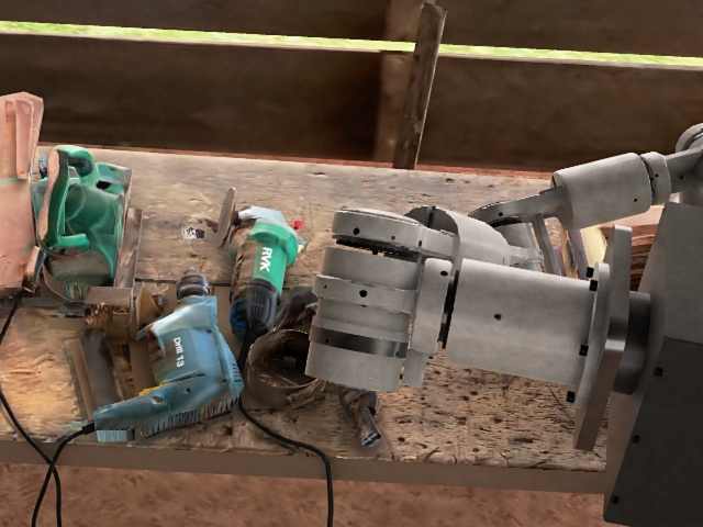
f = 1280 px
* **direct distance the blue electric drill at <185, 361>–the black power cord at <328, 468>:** 0.24 m
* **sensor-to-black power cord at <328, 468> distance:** 1.65 m
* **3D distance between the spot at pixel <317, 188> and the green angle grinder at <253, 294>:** 0.34 m
